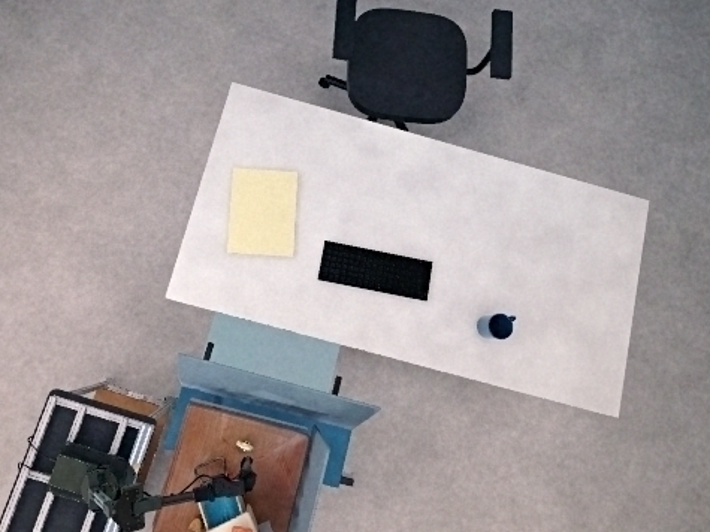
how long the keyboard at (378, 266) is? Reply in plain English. The overall length of the keyboard at (378, 266) works out to 1.2 ft.
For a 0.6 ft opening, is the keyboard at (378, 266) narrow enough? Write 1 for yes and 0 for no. 1
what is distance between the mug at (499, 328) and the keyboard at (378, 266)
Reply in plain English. Straight-line distance, the mug at (499, 328) to the keyboard at (378, 266): 1.4 ft.
